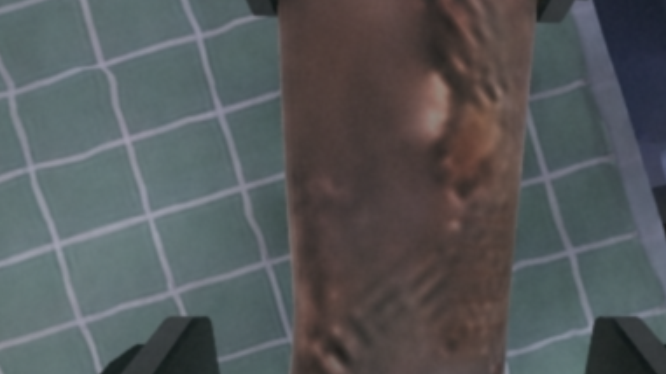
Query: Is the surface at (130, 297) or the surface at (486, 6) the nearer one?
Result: the surface at (486, 6)
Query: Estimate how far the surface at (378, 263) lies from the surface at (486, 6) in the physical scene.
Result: 0.053 metres
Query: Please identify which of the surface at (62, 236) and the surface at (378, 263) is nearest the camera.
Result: the surface at (378, 263)
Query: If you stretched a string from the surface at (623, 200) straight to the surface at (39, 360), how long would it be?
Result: 0.300 metres
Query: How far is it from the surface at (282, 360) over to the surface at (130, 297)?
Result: 0.081 metres
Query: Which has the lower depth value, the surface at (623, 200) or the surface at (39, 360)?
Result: the surface at (623, 200)
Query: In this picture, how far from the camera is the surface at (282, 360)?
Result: 0.228 metres
